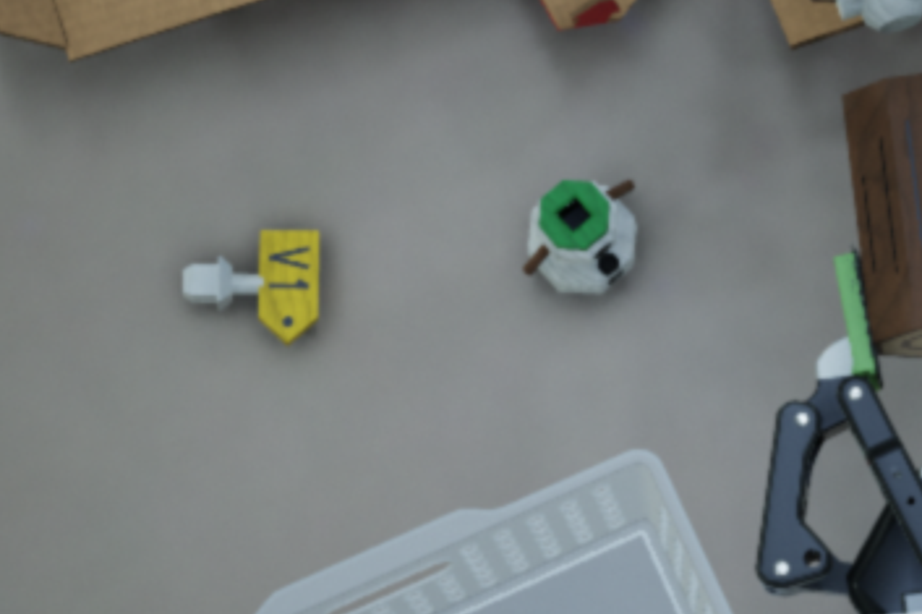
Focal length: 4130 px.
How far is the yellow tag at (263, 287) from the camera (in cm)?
153.0
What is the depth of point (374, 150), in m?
1.557
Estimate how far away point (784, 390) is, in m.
1.528
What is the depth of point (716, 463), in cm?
152.2
